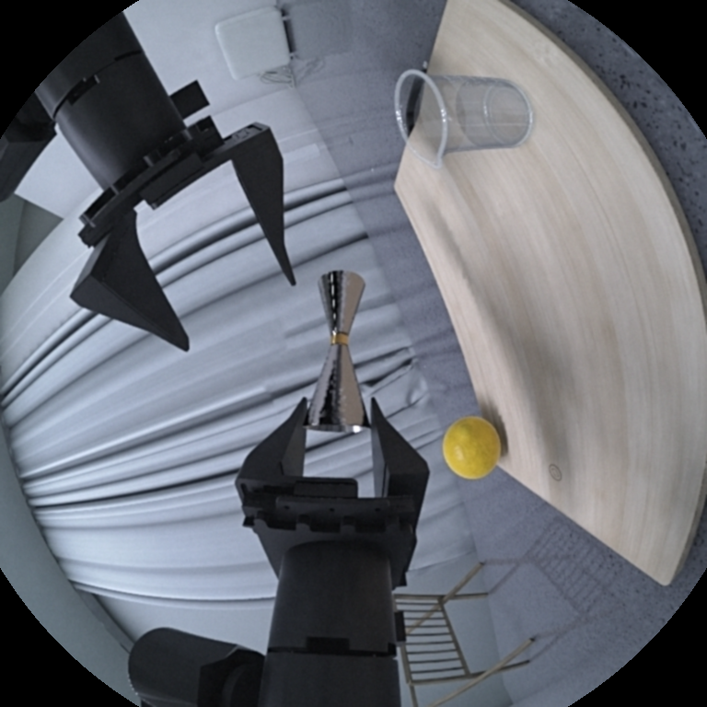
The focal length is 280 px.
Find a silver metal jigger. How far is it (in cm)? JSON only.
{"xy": [341, 386], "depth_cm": 18.0}
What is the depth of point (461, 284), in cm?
26.0
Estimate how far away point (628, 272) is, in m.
0.081
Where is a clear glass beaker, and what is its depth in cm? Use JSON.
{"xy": [473, 102], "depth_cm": 8.2}
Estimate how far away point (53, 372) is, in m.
0.645
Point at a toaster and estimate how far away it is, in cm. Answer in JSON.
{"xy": [246, 52], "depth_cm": 42.7}
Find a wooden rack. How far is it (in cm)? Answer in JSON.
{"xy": [453, 596], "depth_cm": 56.2}
